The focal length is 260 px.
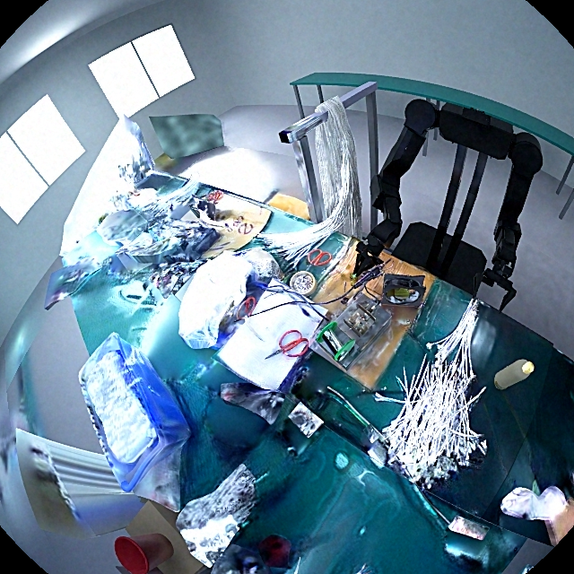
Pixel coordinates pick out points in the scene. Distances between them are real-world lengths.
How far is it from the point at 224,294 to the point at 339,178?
26.13 inches

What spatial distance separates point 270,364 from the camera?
773 millimetres

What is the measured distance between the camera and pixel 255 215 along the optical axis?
1.221m

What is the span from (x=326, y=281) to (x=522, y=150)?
852 millimetres

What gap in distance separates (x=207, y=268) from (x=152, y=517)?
3.946ft

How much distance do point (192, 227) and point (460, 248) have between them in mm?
1630

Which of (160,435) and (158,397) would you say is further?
(158,397)

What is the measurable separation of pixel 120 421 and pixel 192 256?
2.515 feet

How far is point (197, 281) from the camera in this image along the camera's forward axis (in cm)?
91.6

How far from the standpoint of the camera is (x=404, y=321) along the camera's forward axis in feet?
2.555

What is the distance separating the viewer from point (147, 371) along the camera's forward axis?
838mm

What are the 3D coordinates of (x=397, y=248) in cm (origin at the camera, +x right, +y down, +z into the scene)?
(71.3, -24.5, 154.1)

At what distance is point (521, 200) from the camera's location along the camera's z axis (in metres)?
0.619

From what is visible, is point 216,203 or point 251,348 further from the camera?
point 216,203

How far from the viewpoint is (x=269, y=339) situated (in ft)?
2.635

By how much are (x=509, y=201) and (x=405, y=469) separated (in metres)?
0.973

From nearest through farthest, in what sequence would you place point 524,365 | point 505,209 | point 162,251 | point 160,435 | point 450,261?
point 524,365 < point 160,435 < point 505,209 < point 162,251 < point 450,261

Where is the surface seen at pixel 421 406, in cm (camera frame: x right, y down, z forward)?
(38.5, 34.2, 61.0)

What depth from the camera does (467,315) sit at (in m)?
0.722

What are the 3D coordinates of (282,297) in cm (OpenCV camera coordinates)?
(-1.6, 3.4, 85.7)

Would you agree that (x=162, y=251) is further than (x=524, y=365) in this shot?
Yes

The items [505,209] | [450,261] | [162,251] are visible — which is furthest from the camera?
[450,261]

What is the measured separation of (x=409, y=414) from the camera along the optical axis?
0.615 m
